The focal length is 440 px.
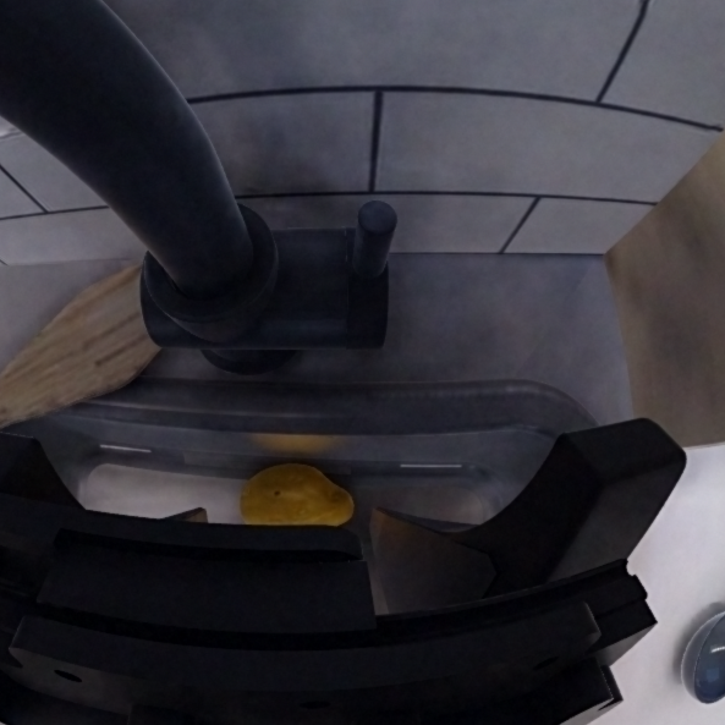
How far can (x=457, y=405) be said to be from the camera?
12.8cm

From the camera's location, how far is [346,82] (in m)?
0.069

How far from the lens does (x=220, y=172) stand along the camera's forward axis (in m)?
0.064

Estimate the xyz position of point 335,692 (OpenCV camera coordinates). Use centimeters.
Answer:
(0.0, 2.4, 2.6)

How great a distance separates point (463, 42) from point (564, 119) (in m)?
0.033

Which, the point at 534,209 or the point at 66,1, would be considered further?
the point at 534,209

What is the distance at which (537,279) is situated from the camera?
14.4cm

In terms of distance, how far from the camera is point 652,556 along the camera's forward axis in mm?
126

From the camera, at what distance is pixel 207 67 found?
0.062 m

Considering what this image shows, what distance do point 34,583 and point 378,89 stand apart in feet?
0.316

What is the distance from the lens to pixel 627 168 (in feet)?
0.313

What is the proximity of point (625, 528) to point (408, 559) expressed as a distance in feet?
0.228

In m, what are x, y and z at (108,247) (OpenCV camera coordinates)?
(-0.086, -0.038, 0.127)

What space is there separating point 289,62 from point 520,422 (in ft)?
0.373

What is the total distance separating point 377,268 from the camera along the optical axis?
0.094 meters

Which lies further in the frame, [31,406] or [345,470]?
[345,470]

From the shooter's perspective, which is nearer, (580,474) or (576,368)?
(580,474)

